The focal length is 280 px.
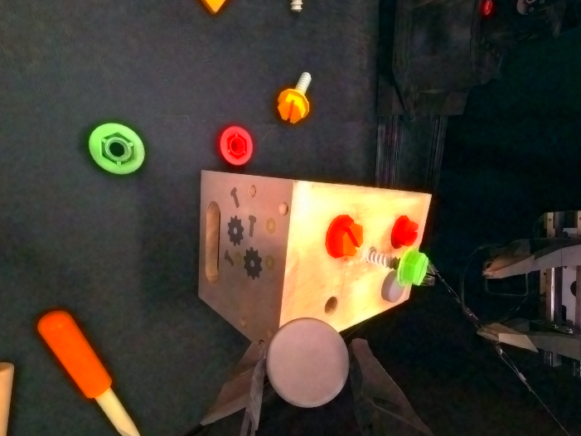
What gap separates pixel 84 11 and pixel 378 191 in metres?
0.238

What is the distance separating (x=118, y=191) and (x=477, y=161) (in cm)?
57.8

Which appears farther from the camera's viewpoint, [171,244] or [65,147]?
[171,244]

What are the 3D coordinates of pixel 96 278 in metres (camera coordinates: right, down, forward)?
(-0.155, 0.051, 0.218)

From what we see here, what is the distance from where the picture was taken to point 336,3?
0.340 m

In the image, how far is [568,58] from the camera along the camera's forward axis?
447 millimetres

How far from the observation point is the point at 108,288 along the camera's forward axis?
0.224 meters

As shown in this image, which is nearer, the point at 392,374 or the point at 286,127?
the point at 286,127

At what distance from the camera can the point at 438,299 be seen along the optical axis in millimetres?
555

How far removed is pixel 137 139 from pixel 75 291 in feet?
0.412

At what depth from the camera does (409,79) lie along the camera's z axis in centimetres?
39.8

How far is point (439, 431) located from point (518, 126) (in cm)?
49.0

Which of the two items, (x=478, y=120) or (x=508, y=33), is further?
(x=478, y=120)

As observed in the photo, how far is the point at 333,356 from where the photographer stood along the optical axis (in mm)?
100

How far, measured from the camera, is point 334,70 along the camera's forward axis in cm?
35.6

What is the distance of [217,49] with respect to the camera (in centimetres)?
25.8

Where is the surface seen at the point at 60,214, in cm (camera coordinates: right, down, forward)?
(-16.4, 0.0, 19.9)
